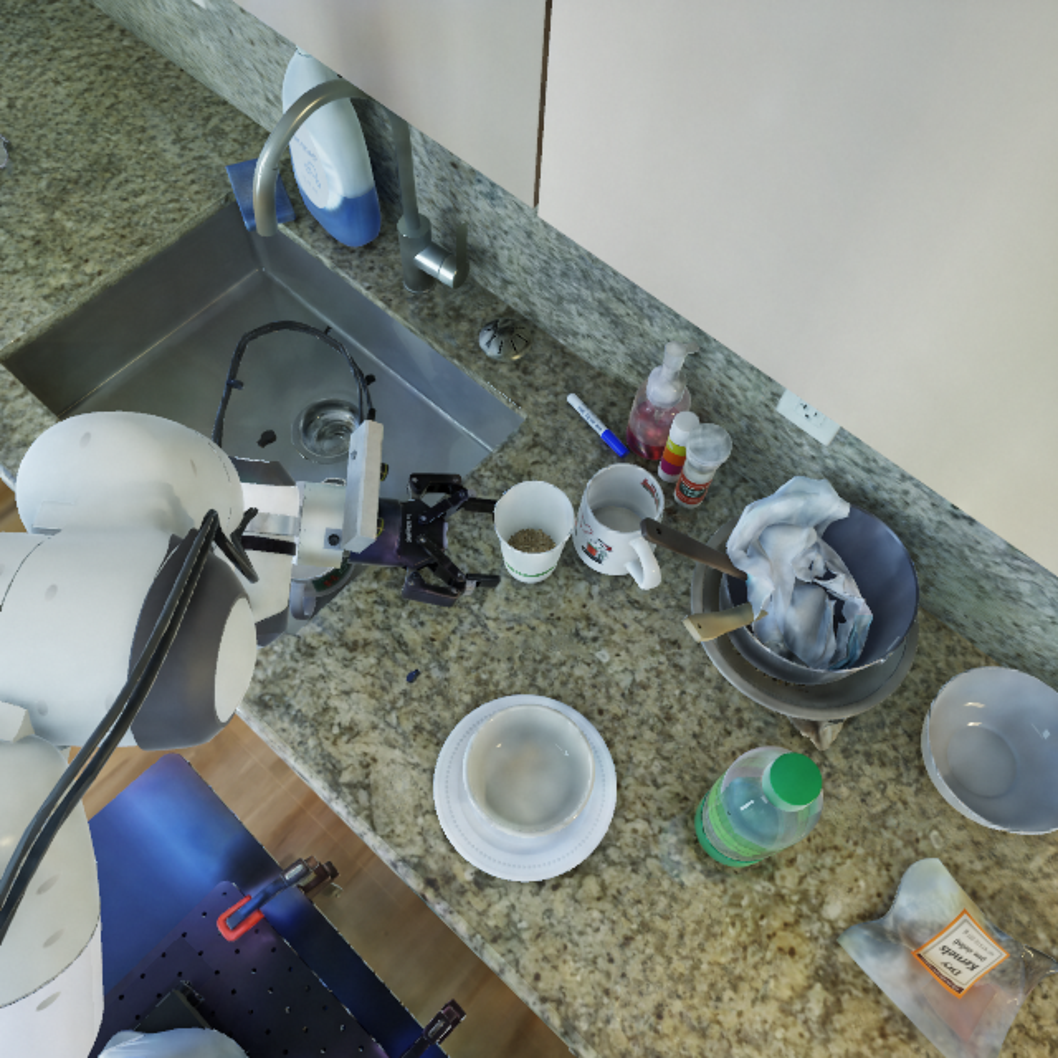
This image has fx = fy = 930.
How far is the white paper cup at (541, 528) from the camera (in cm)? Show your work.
True size ≈ 8.6 cm
Opposite edges: (499, 540), (575, 519)
Size in the image = √((575 - 499)² + (540 - 519)²) = 79 px
Distance from the camera = focal length · true size / size in the image = 930 · 8.6 / 79 = 101.2 cm
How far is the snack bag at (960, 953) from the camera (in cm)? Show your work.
True size ≈ 12.1 cm
Opposite edges: (902, 1012), (992, 922)
Size in the image = √((992 - 902)² + (1012 - 922)²) = 127 px
Distance from the camera = focal length · true size / size in the image = 930 · 12.1 / 127 = 88.6 cm
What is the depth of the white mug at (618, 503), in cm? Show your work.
True size ≈ 13.0 cm
Opposite edges: (615, 575), (620, 463)
Size in the image = √((620 - 615)² + (575 - 463)²) = 112 px
Distance from the camera = focal length · true size / size in the image = 930 · 13.0 / 112 = 107.9 cm
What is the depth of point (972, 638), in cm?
105.7
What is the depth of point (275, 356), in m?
1.413
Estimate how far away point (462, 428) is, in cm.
136.5
